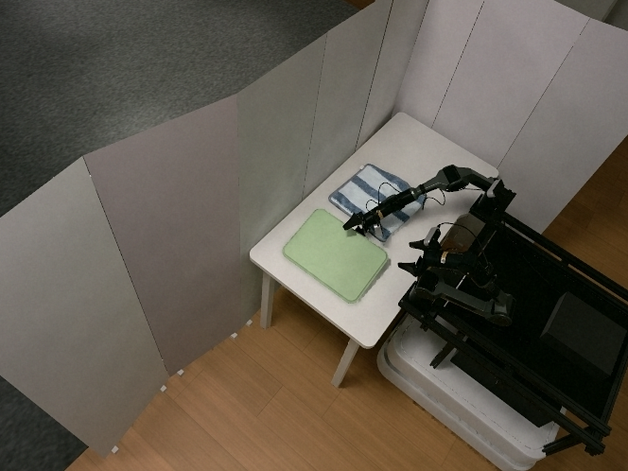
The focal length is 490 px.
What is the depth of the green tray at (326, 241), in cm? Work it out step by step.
Physical size ≈ 36.7 cm
Opposite edges: (299, 228), (371, 280)
Apparent size = √((371 - 299)² + (280 - 228)²) = 89 px
Distance = focal length × physical size / apparent size = 490 × 36.7 / 89 = 202.1 cm
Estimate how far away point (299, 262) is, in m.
1.96
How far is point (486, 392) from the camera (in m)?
2.19
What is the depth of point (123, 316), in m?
1.62
